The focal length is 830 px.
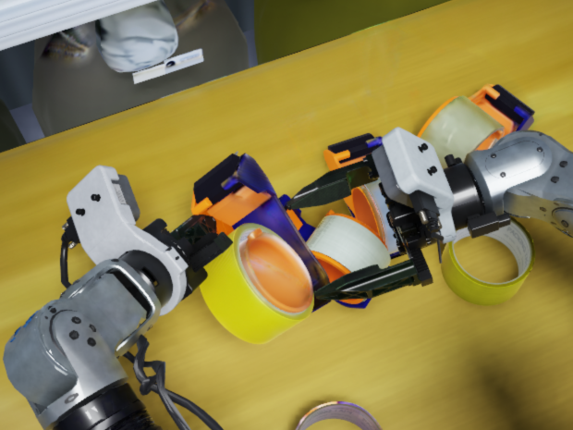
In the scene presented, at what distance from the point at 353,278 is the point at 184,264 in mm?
127

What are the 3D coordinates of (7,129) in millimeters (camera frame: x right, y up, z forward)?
(-401, 124, 1188)

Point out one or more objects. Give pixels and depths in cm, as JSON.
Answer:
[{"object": "white roll", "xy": [335, 412], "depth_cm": 76.2}, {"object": "yellow tape roll", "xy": [495, 293], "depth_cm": 81.1}]

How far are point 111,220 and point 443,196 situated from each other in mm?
244

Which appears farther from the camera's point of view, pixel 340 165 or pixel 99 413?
pixel 340 165

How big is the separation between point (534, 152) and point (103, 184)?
1.061 ft

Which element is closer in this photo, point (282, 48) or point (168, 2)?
point (168, 2)

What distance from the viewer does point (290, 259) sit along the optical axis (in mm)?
707

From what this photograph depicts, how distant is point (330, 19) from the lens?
47.39 inches

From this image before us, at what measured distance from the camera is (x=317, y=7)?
1203 mm

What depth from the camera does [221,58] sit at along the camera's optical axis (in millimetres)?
1189

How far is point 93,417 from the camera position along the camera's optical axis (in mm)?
495

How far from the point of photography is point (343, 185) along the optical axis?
663 millimetres

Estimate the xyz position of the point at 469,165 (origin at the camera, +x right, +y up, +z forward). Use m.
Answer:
(0.139, 0.037, 0.628)

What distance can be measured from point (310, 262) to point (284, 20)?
2.085 ft

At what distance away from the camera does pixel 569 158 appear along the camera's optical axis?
611mm

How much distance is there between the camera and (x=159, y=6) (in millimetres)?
970

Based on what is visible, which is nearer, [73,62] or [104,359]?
[104,359]
